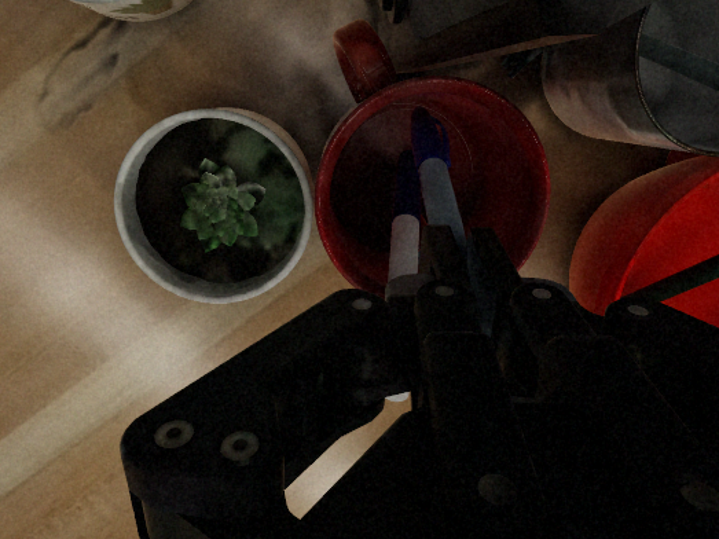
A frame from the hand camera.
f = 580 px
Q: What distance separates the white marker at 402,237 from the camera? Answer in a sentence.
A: I'd estimate 235mm.
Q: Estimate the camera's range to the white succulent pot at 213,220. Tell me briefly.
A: Roughly 243mm.
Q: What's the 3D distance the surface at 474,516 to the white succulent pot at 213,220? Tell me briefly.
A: Just about 196mm.
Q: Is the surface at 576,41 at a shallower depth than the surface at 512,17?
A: no
